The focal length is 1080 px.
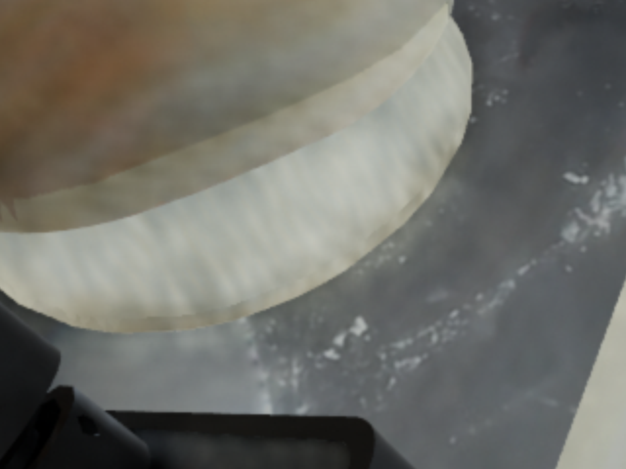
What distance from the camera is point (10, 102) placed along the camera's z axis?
277mm

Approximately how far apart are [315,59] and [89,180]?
0.065 meters

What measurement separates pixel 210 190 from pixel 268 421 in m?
0.167

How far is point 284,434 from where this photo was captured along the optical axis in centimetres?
13.9

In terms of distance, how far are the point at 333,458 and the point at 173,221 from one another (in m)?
0.188

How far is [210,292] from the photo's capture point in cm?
30.9

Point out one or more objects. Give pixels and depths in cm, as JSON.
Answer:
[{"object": "folded oval dough", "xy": [239, 53], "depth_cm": 28.1}]

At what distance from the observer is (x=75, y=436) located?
15.9 centimetres

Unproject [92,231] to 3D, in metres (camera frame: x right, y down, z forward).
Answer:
(-0.060, 0.000, 0.306)

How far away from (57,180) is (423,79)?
11.7cm

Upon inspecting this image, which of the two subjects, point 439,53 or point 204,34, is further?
point 439,53

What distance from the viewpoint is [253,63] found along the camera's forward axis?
280 mm

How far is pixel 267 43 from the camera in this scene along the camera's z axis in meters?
0.283

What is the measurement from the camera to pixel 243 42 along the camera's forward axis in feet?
0.926

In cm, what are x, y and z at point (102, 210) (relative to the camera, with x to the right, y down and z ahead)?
(-5.2, -0.6, 27.7)

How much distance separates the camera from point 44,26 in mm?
288
